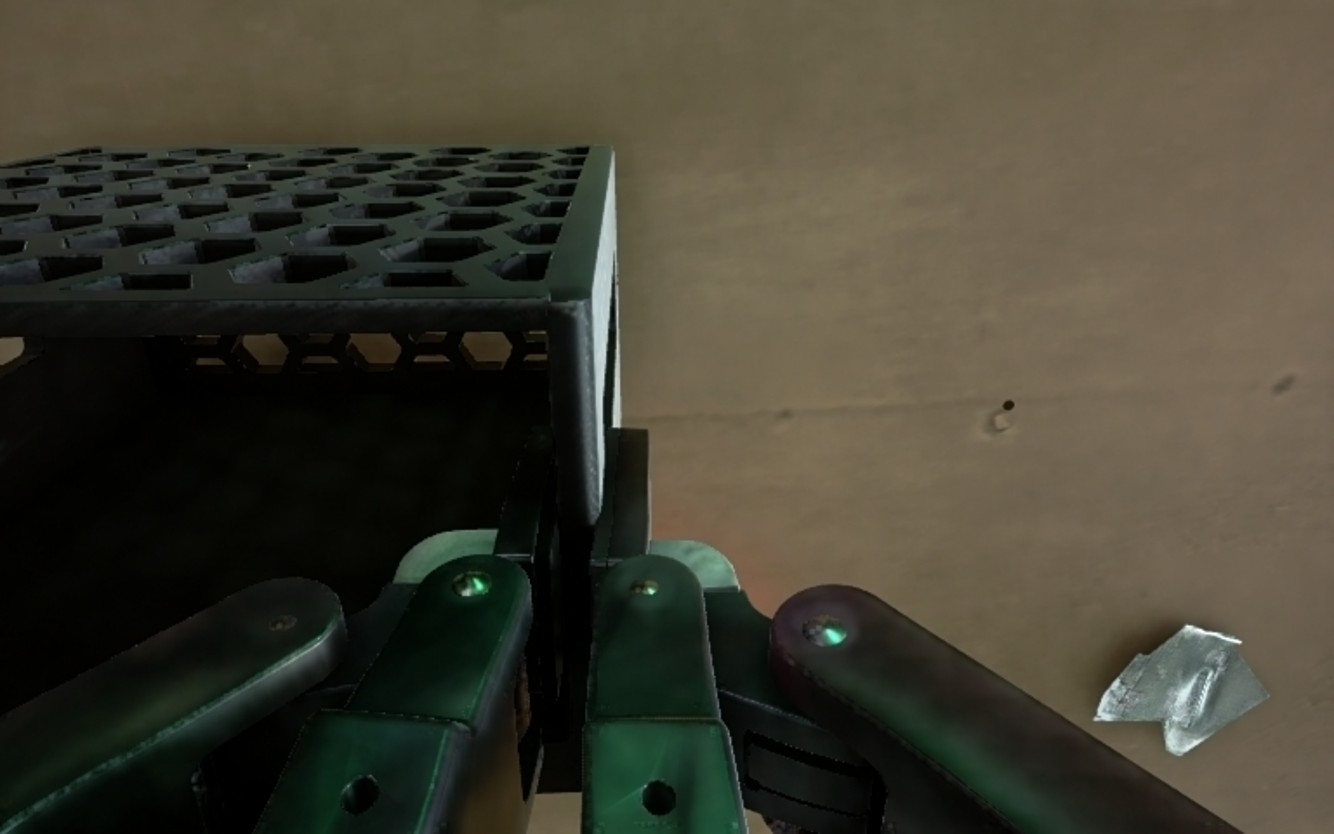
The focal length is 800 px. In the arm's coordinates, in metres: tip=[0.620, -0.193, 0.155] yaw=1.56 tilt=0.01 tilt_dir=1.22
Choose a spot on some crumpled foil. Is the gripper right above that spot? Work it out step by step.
Crumpled foil: at (1209, 690)
Going straight down, the gripper lands at: (625, 271)
Error right in the picture ≈ 0.224 m
Error up in the picture ≈ -0.167 m
Picture right, in the arm's axes = (cos(yaw), sin(yaw)) = (cos(1.56), sin(1.56)) = (0.011, 1.000)
Picture up, in the arm's axes = (-sin(yaw), cos(yaw)) = (-1.000, 0.011)
Move = error right × picture right + error up × picture up = 0.224 × (0.011, 1.000) + (-0.167) × (-1.000, 0.011) = (0.169, 0.222) m
New position = tip + move = (0.620, -0.193) + (0.169, 0.222) = (0.789, 0.029) m
Distance to move = √(0.169² + 0.222²) = 0.279 m
Lined up (within 0.02 m)? 0.279 ≥ 0.02, so no
